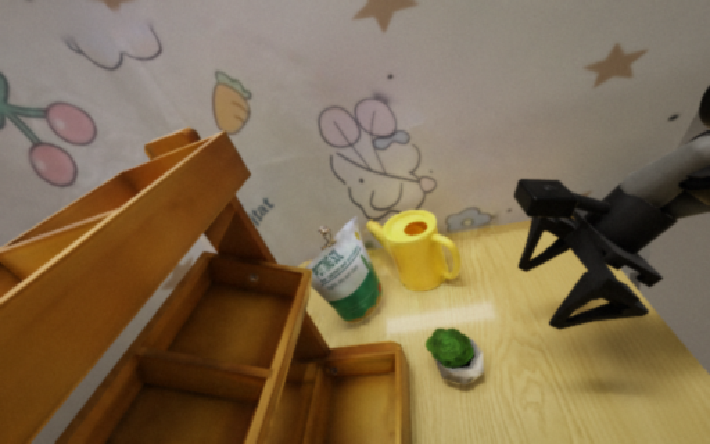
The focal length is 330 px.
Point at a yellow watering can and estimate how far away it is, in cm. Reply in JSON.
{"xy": [408, 237], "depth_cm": 56.4}
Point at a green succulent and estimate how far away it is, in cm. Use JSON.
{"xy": [448, 358], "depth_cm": 43.2}
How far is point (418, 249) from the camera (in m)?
0.55
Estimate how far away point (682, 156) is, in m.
0.27
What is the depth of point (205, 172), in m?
0.27
